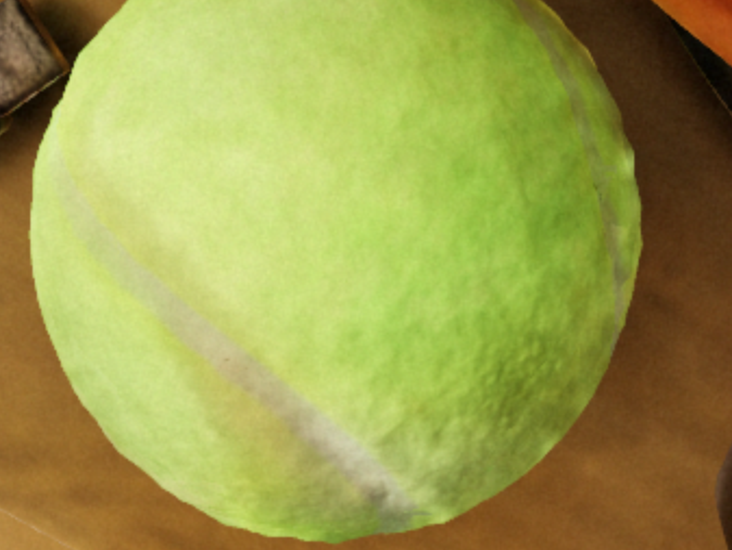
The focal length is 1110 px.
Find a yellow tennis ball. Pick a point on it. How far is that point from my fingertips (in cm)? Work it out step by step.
Where the fingertips would meet: at (263, 306), depth ≈ 10.6 cm
Yellow tennis ball: at (237, 181), depth ≈ 8.7 cm
Ahead = object depth − fingertip depth = 8.7 − 10.6 = -1.9 cm
Right of the fingertips ≈ -0.2 cm
Down from the fingertips ≈ -1.2 cm
Straight-line distance = √(ahead² + right² + down²) = √((-1.9)² + (-0.2)² + (-1.2)²) = 2.3 cm
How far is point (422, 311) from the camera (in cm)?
8.7
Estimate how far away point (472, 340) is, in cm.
8.9
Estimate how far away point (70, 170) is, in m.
0.098
